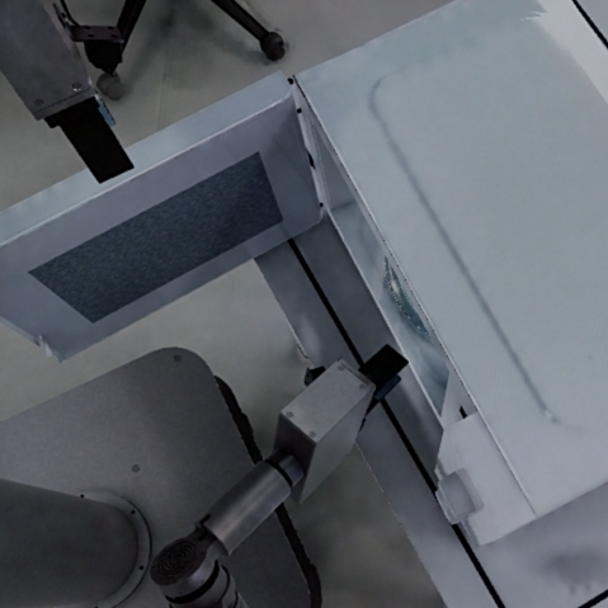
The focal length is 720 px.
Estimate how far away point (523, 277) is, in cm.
60.0
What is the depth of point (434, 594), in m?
1.53
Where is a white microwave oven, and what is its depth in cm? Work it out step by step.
Position in the image: (515, 282)
Edge pixels: (305, 69), (534, 520)
Span in pixels = sqrt((534 - 305)^2 + (520 - 69)^2) = 506 px
Physical span: about 44.2 cm
Distance = focal length * physical span / span in pixels = 720 * 44.2 / 506 = 62.9 cm
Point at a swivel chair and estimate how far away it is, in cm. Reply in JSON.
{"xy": [128, 20], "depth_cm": 177.7}
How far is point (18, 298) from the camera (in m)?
0.69
